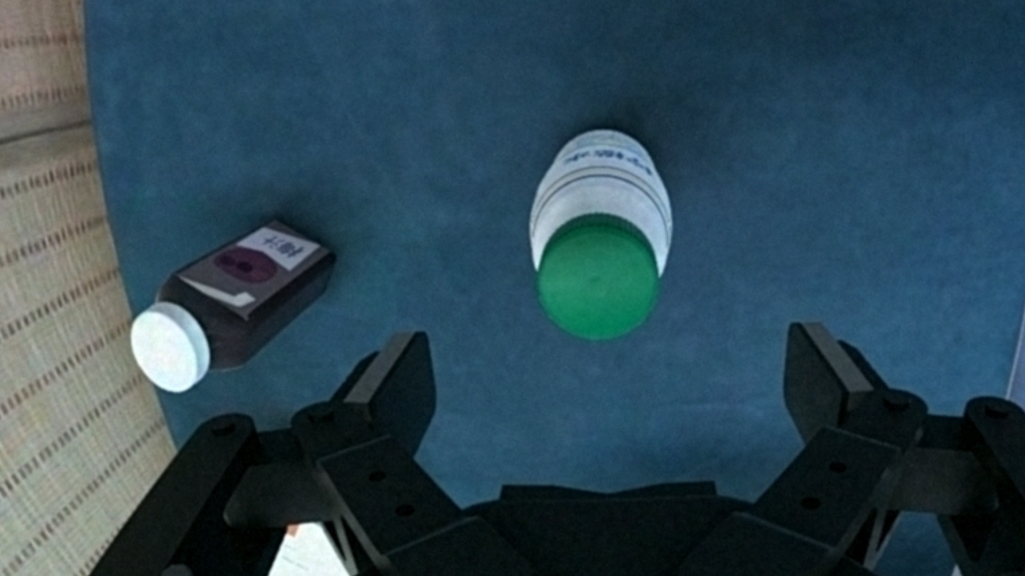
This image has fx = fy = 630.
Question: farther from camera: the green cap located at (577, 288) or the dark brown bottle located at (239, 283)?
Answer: The dark brown bottle.

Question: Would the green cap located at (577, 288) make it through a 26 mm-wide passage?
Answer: Nope.

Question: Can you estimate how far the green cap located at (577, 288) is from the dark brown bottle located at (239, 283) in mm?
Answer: 221 mm.

